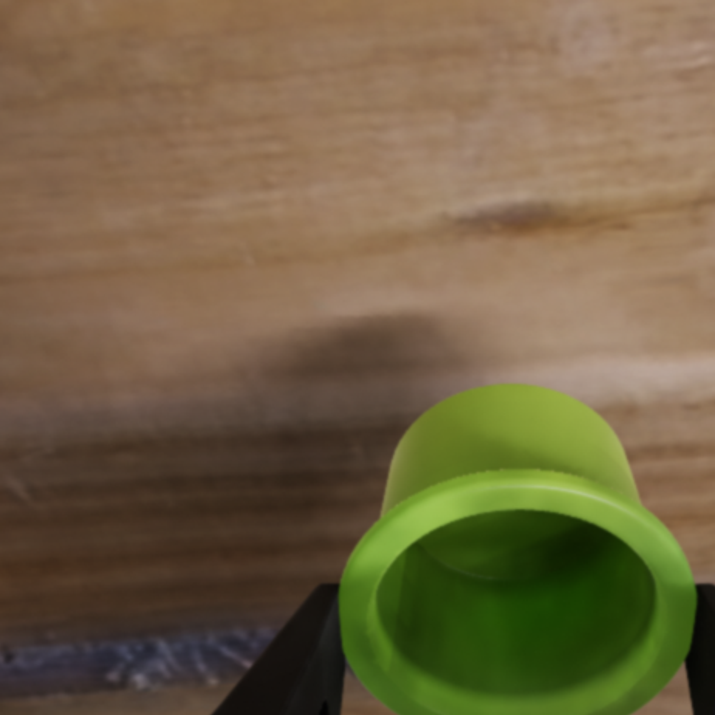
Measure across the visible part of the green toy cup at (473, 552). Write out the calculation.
Actual size ≈ 4.3 cm
Endpoints: (352, 552), (682, 552)
Apparent size = 682 - 352 = 330 px
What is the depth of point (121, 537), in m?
0.228
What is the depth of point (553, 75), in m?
0.177
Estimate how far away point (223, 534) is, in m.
0.228
